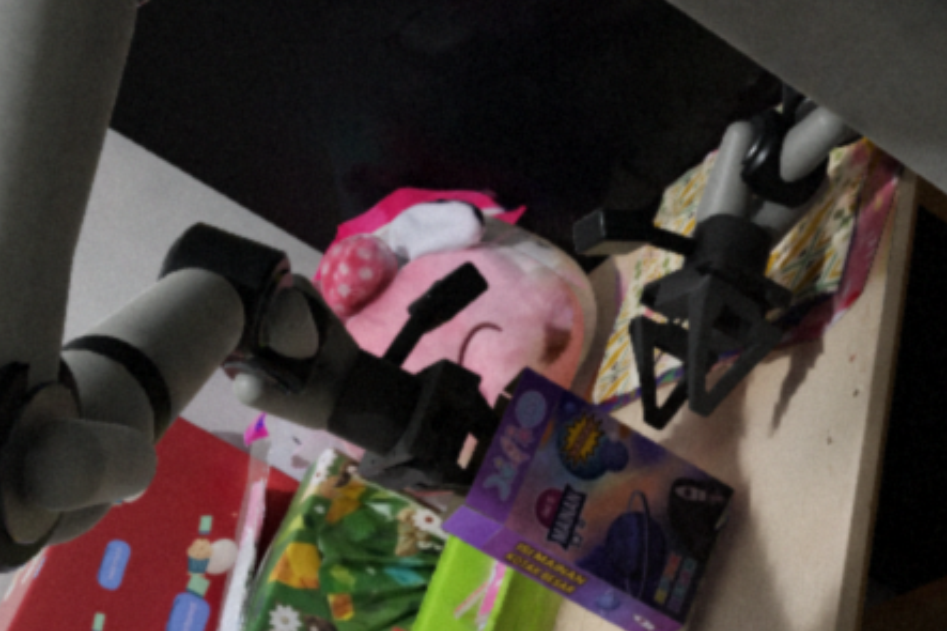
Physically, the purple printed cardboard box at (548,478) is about 0.175 m in length.
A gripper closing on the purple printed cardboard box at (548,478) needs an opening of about 0.117 m.
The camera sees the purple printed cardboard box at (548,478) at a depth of 0.967 m.
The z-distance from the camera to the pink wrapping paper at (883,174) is 1.087 m.
